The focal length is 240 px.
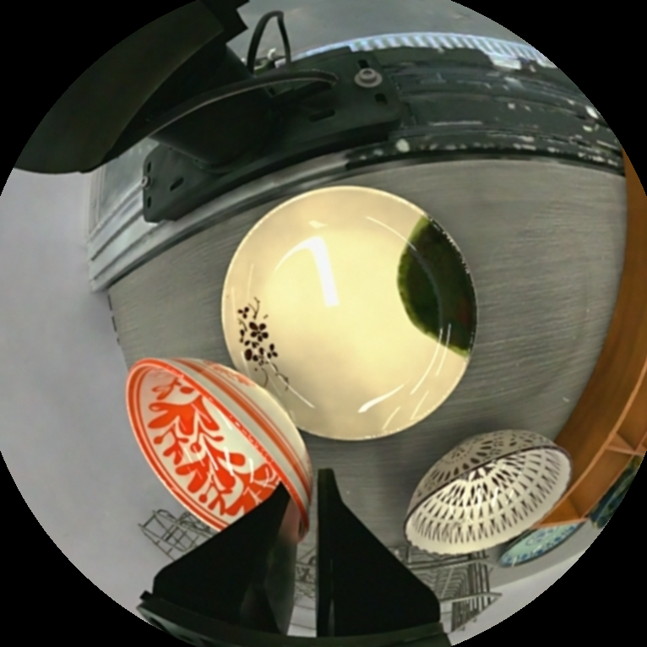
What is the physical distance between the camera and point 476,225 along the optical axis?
0.113m

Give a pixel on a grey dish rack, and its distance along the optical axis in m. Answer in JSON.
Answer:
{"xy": [434, 561], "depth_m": 0.120}

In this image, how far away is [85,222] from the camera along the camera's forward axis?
21.7 centimetres

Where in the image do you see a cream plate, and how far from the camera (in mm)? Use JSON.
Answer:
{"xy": [302, 290], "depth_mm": 143}

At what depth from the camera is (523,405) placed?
0.124m

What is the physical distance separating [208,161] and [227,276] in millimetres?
74

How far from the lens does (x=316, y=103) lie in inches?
3.80

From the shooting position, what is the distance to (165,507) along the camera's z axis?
26.6 centimetres

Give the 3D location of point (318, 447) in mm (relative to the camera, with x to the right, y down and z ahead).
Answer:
(-4, 98, 172)

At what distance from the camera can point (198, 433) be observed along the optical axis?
0.427ft

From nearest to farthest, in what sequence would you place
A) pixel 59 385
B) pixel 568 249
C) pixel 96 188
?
pixel 568 249
pixel 59 385
pixel 96 188

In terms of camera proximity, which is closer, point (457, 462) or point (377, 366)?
point (457, 462)

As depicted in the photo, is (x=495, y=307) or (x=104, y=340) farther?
(x=104, y=340)

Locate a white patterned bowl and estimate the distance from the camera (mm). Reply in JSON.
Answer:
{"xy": [498, 502], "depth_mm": 113}

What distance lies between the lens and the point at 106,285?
0.738 ft

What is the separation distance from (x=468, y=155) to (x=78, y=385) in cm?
48.5

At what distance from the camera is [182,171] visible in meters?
0.126

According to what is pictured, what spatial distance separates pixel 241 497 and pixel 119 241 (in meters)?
0.280

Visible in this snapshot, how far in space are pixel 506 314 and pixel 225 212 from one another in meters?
0.209

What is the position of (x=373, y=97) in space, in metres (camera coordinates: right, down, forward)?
(0.028, -0.125, 0.088)
